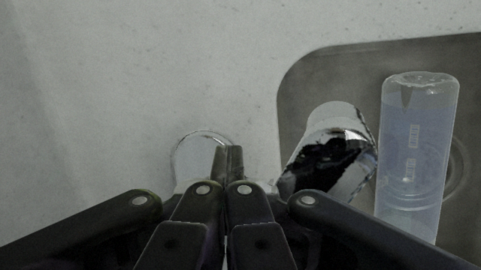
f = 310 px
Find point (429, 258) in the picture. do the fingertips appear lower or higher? higher
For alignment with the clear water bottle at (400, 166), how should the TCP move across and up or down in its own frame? right: 178mm, down: 90mm
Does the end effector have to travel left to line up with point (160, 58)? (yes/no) yes
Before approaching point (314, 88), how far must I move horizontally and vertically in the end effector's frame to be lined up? right: 96mm, down: 21mm
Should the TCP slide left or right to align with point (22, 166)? left
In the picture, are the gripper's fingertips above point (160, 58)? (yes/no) no
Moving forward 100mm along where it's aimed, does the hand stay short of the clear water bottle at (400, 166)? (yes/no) yes
